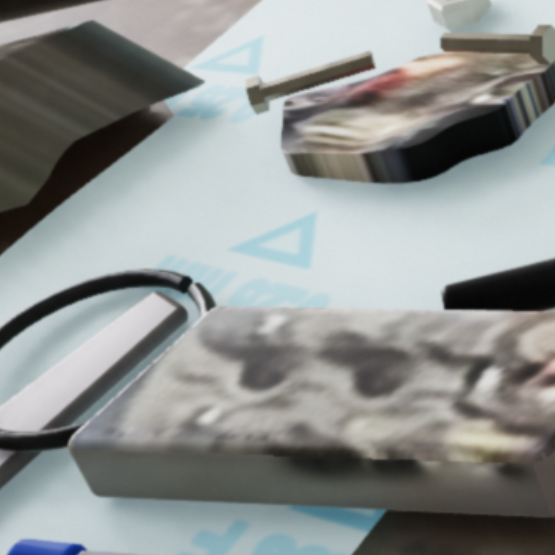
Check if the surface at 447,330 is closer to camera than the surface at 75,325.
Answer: Yep.
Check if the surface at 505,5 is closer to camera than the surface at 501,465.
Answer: Nope.
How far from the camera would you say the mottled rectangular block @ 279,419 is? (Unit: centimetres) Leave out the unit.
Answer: 32.2
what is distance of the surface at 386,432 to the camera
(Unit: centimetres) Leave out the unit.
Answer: 31.0
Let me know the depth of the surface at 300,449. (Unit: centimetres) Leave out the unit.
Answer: 31.5
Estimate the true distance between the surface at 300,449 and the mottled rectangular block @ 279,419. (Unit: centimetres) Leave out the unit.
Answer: 1.0
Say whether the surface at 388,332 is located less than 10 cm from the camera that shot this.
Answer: Nope.
